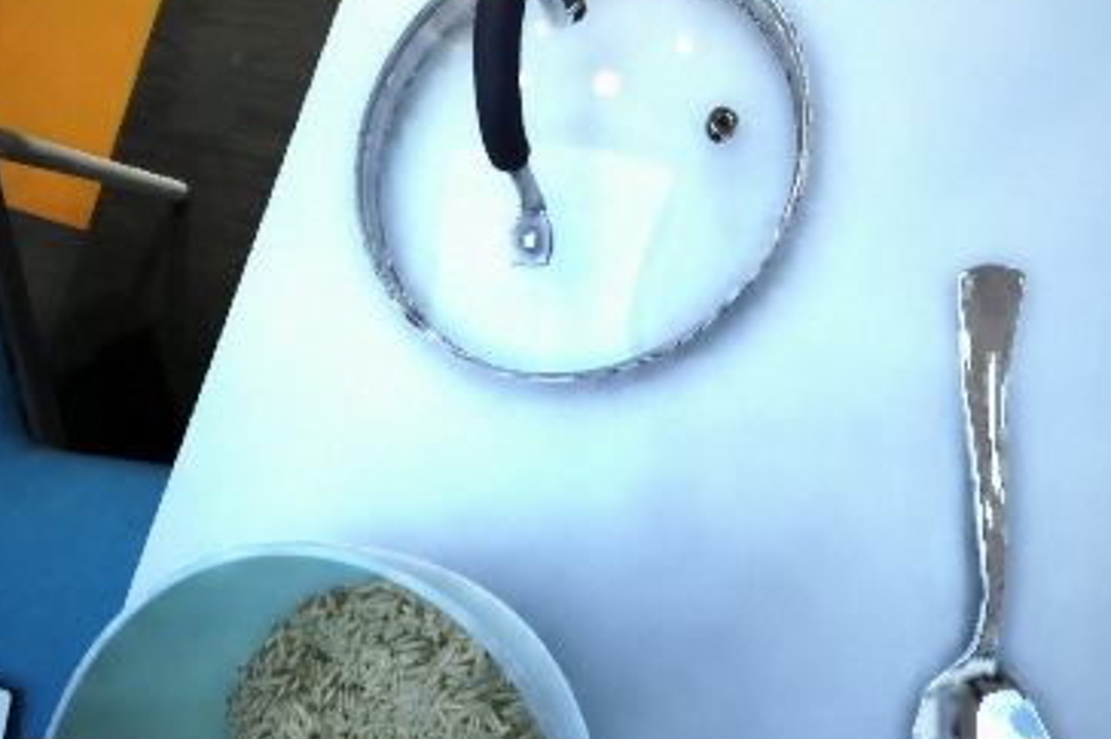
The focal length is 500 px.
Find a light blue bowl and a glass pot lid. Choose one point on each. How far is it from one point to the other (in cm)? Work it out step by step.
Light blue bowl: at (227, 600), depth: about 14.8 cm
Glass pot lid: at (630, 172), depth: about 15.9 cm
Difference in the image plane: about 17.7 cm
Depth difference = 15.9 - 14.8 = 1.1 cm
Straight-line distance = sqrt(difference in the image plane^2 + depth difference^2) = sqrt(17.7^2 + 1.1^2) = 17.7 cm
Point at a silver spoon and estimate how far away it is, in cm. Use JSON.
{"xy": [944, 728], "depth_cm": 15.2}
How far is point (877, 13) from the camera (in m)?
0.172
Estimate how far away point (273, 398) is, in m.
0.214
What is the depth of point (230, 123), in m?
1.021
